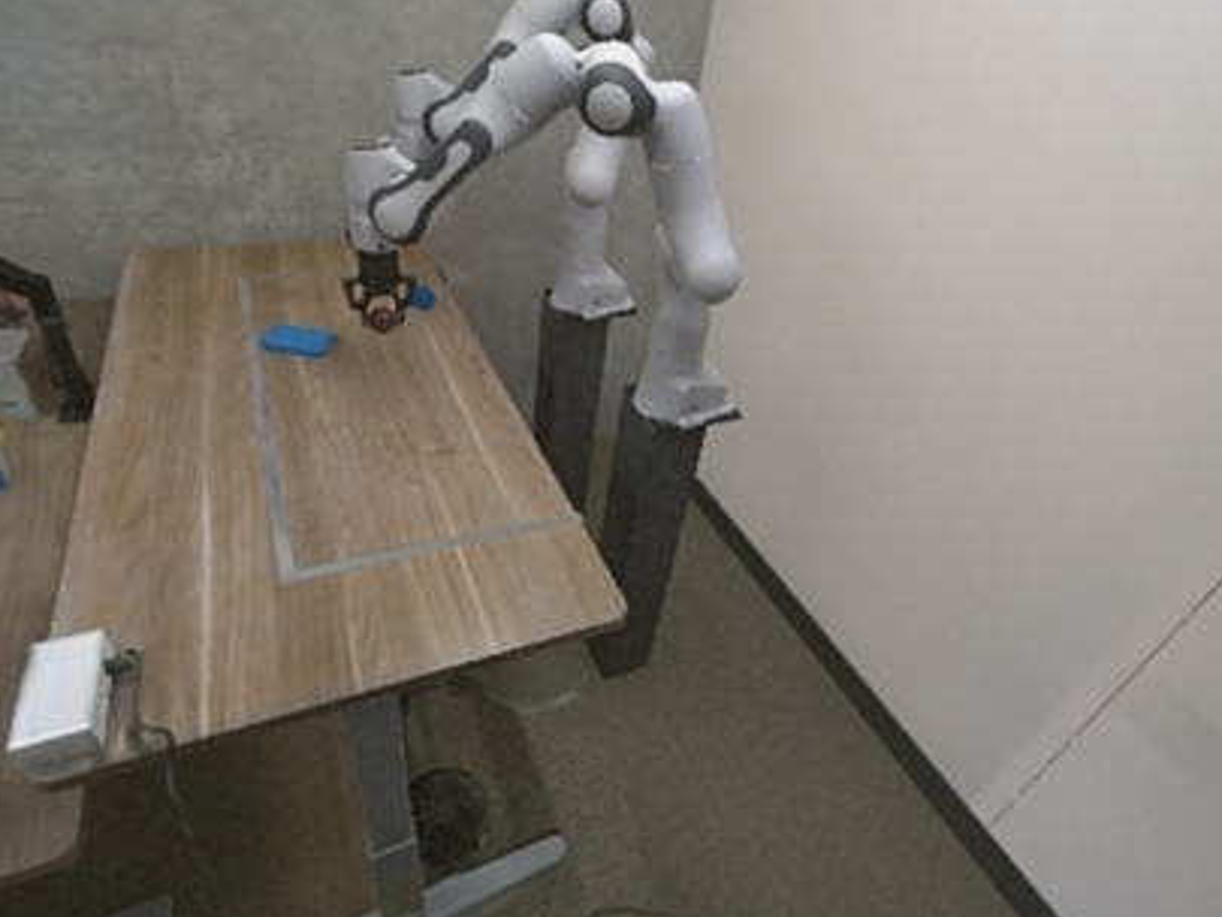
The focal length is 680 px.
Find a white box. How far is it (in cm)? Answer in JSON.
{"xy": [55, 707], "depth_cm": 74.6}
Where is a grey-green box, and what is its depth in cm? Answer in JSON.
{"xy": [4, 378], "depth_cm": 131.4}
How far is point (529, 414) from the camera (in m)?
2.609
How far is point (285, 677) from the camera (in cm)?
86.1
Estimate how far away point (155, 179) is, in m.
1.691
